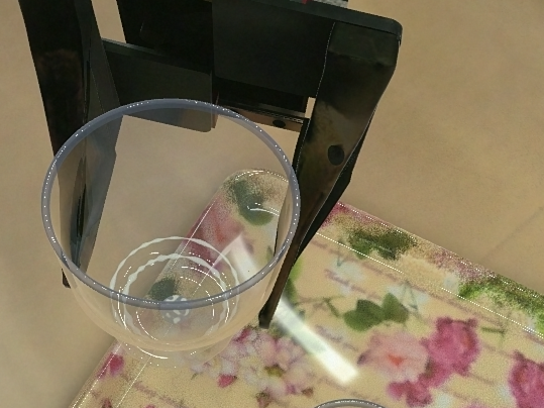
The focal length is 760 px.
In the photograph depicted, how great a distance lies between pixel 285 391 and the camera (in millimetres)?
383

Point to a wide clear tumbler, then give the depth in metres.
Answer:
(171,216), 0.318 metres

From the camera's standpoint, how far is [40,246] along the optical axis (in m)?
0.422

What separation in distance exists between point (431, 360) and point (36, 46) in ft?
0.845

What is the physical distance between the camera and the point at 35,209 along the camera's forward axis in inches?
17.15

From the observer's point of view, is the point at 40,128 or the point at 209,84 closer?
the point at 209,84

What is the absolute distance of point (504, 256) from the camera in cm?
45.1

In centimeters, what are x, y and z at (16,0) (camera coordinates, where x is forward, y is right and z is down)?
(52.9, -17.4, -13.9)

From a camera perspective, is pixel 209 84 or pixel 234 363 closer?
pixel 209 84

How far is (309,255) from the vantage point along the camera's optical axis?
0.432 meters

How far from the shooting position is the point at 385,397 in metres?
0.386

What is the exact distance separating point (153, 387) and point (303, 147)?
175mm

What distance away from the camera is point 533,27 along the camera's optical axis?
1.887 ft

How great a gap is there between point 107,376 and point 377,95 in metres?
0.206

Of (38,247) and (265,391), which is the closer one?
(265,391)

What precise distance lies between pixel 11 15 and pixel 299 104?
0.942 feet

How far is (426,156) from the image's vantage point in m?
0.490

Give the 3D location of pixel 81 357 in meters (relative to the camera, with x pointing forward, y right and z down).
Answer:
(0.389, -0.097, 0.078)
